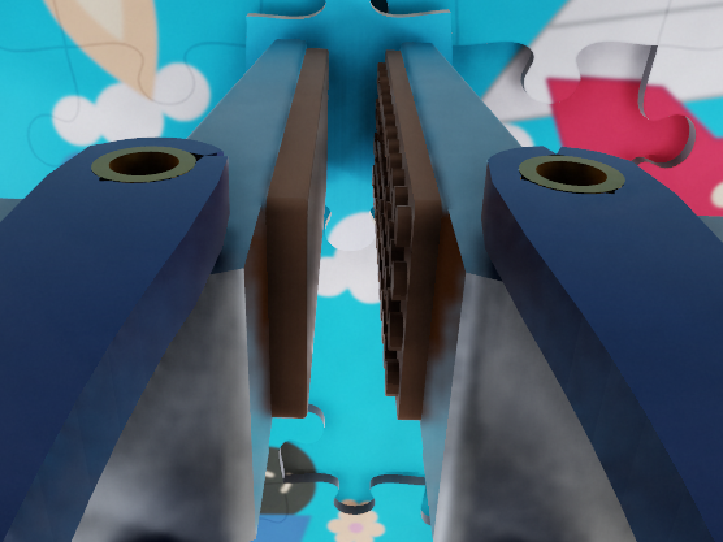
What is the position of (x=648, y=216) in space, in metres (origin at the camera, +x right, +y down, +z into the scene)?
(0.015, -0.003, 0.038)

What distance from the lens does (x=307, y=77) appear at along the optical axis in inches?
3.28

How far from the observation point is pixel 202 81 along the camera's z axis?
10.3cm

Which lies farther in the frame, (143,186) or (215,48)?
(215,48)

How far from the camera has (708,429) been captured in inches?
0.92

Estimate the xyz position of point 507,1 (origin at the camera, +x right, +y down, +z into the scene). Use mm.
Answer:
(20, -36, 98)

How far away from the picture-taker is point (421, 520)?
14.4 centimetres

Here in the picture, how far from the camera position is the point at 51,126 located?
10.6 cm

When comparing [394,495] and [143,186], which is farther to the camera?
[394,495]

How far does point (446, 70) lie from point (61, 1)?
0.177 feet

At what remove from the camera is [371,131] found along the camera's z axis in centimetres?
10.4

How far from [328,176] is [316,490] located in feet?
0.21

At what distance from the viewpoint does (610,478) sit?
0.03 m

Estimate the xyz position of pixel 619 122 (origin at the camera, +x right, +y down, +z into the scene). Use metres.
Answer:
(0.038, -0.022, 0.108)

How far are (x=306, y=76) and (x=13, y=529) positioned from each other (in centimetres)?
7.1

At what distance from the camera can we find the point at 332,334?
126 mm

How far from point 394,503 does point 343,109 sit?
79 mm

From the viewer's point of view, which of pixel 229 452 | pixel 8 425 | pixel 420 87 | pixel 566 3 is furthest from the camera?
pixel 566 3

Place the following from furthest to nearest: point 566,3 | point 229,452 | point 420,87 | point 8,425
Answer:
point 566,3, point 420,87, point 229,452, point 8,425

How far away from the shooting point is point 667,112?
4.15 inches

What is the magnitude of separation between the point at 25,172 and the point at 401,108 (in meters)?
0.07

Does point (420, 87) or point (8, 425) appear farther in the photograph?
point (420, 87)

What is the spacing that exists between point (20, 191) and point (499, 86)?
0.07 m
